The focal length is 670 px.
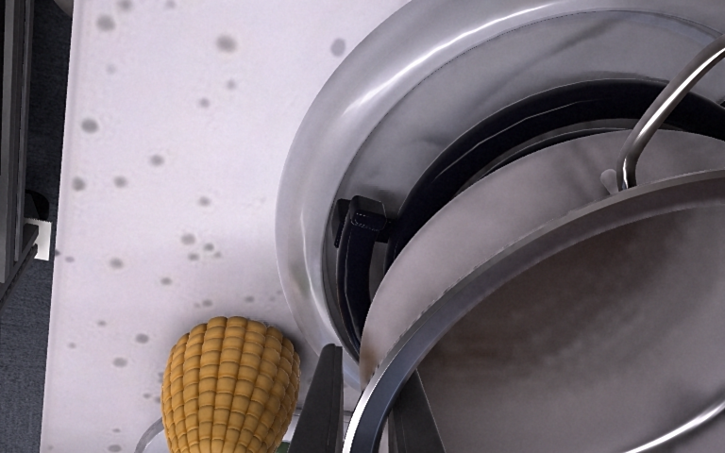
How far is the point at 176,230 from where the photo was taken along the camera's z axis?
0.504ft

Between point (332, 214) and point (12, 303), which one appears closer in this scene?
point (332, 214)

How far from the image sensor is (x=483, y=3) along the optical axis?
0.123m

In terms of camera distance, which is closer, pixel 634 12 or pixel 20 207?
pixel 634 12

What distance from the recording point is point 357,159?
14.3 cm

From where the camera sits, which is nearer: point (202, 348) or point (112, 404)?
point (202, 348)

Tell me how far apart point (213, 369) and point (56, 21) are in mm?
632

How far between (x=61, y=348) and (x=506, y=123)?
0.123 metres

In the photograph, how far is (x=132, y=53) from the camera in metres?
0.131

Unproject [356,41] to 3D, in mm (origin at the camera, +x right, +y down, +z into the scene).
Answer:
(-1, -37, 134)

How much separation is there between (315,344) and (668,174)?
100mm

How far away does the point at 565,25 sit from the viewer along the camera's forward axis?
132mm

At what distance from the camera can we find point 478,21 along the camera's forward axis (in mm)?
123

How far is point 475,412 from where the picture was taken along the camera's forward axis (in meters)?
0.132

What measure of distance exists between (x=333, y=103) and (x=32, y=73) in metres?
0.672

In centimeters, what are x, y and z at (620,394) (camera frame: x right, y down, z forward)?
(5.2, 3.4, 13.5)

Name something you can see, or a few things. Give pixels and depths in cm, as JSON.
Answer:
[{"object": "yellow corn", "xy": [239, 392], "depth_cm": 15.2}]

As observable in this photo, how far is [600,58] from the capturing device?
0.449ft
